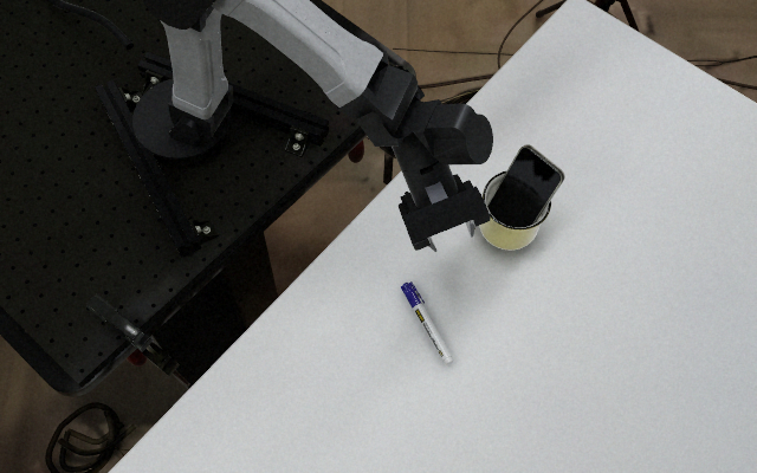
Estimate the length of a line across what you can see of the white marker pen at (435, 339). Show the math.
Physical size ≈ 9.6 cm
Edges: (416, 305), (450, 364)
Size in pixels = √((450 − 416)² + (364 − 305)²) = 68 px
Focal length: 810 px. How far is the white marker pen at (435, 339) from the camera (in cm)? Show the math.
Depth = focal length × physical size ÷ size in pixels = 810 × 9.6 ÷ 68 = 114.4 cm
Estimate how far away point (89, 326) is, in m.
1.06
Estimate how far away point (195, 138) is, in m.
1.12
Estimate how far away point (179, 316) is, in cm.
133.6
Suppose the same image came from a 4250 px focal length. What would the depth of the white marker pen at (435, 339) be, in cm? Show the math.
Depth = focal length × physical size ÷ size in pixels = 4250 × 9.6 ÷ 68 = 600.0 cm
